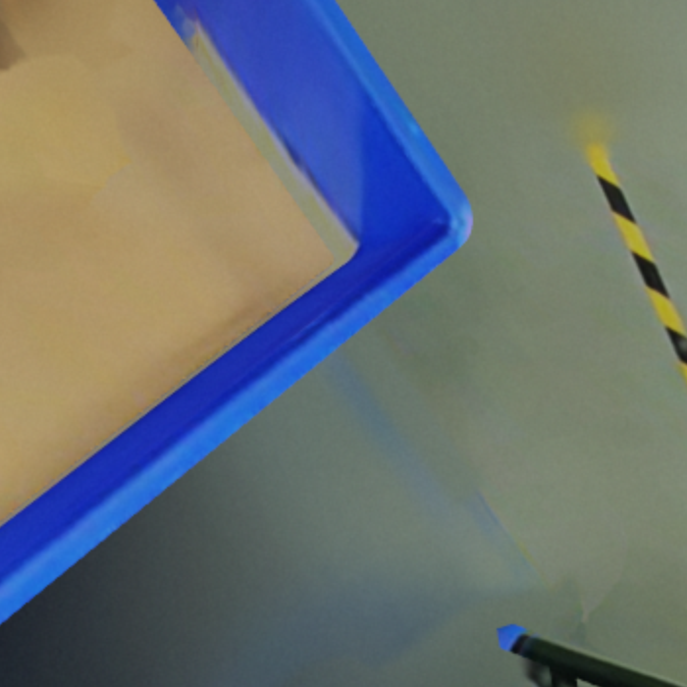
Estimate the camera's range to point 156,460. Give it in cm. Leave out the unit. 33.8
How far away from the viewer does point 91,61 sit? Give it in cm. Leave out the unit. 46.6
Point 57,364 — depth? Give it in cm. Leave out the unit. 43.9
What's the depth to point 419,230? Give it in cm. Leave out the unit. 42.8
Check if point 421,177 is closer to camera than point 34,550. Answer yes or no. no
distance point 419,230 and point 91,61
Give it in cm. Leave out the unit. 22.2
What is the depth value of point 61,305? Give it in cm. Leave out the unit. 44.3
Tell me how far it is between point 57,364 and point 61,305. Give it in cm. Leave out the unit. 3.4
